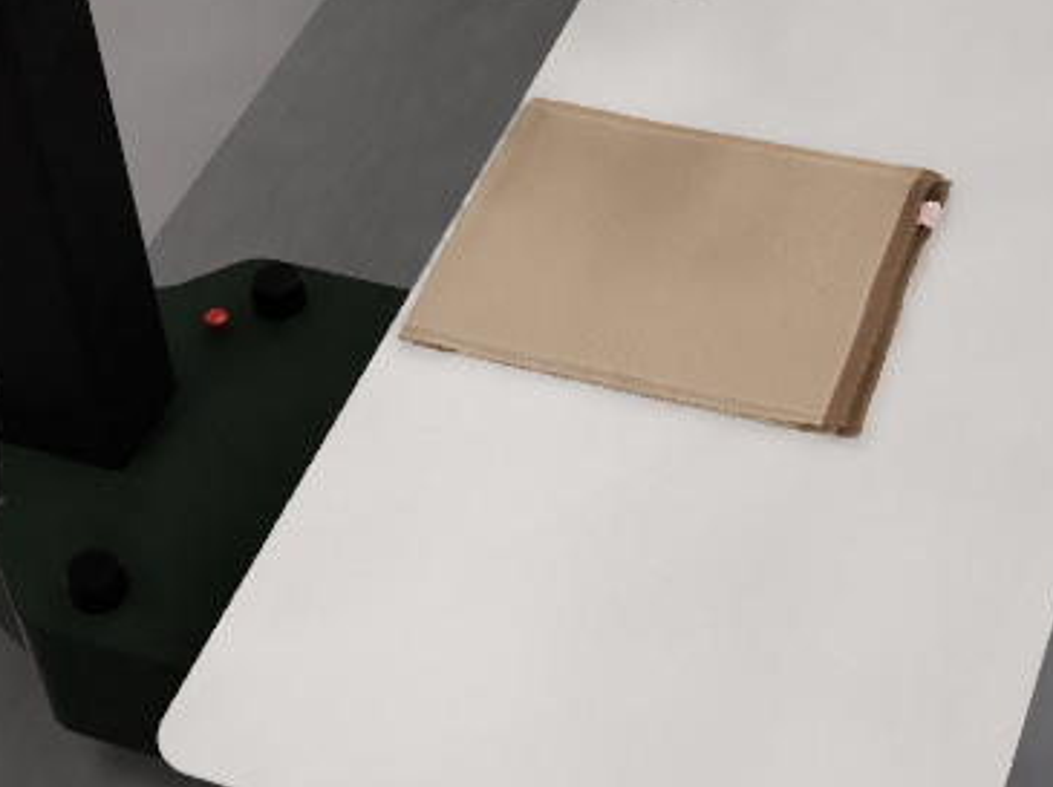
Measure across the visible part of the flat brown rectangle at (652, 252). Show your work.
Real size ≈ 38.8 cm
Edges: (465, 211), (899, 308)
Size in pixels = √((899 − 465)² + (308 − 211)²) = 445 px
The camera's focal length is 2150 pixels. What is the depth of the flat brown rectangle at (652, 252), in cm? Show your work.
Distance = focal length × real size ÷ size in pixels = 2150 × 38.8 ÷ 445 = 187.5 cm
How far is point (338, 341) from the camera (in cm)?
251.6
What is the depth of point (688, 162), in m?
1.935
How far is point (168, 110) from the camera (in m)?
3.323
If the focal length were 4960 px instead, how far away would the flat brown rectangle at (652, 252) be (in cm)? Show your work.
Distance = focal length × real size ÷ size in pixels = 4960 × 38.8 ÷ 445 = 432.5 cm
